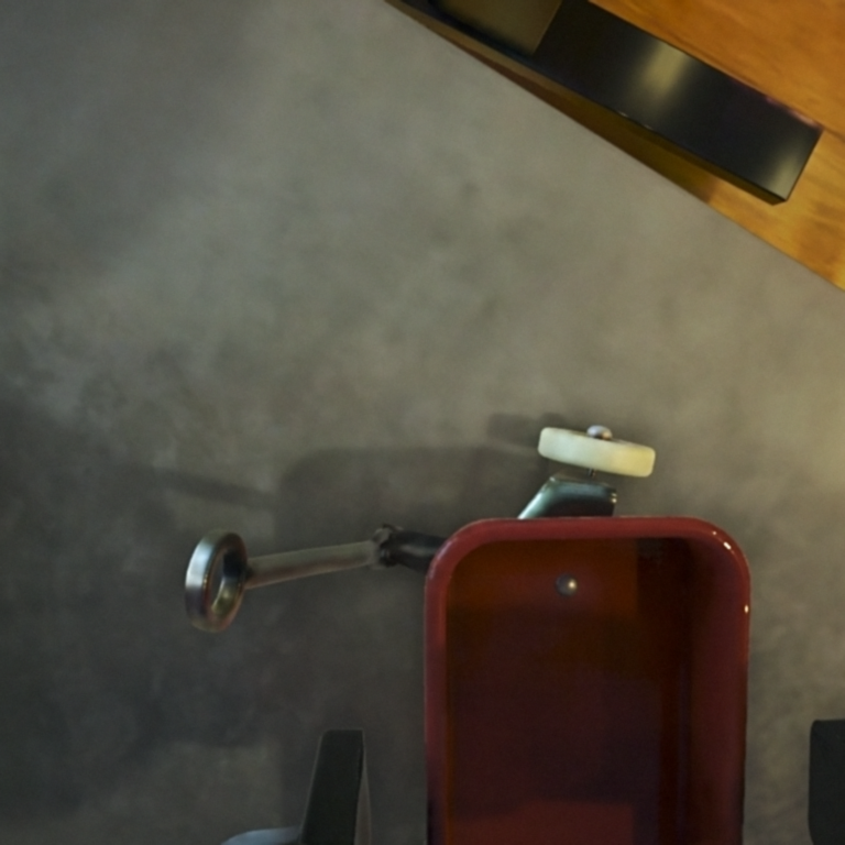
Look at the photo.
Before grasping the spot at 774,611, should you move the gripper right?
Yep

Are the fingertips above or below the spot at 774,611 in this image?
Below

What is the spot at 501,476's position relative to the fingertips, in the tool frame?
0.01 m to the left, then 0.05 m up, then 0.02 m forward

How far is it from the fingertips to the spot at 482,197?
0.10 m

